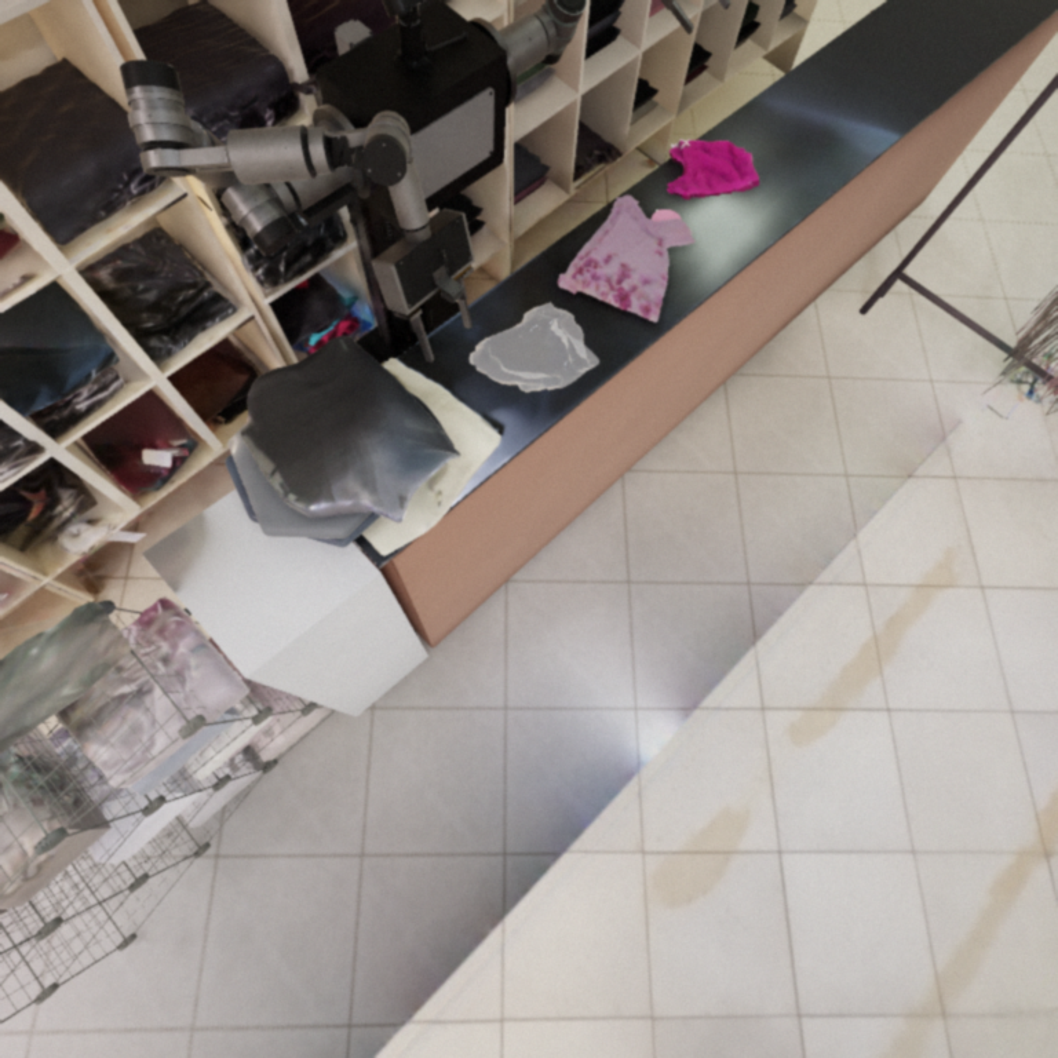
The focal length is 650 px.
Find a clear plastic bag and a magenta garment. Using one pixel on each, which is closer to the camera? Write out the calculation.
Clear plastic bag: pixel (500, 357), depth ≈ 134.5 cm
Magenta garment: pixel (729, 166), depth ≈ 153.2 cm
Depths: 134.5 < 153.2
Closer: clear plastic bag
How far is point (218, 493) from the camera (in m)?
2.331
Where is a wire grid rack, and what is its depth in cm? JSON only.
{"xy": [50, 845], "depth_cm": 112.0}
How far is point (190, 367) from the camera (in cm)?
211.5
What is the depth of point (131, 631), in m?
1.360
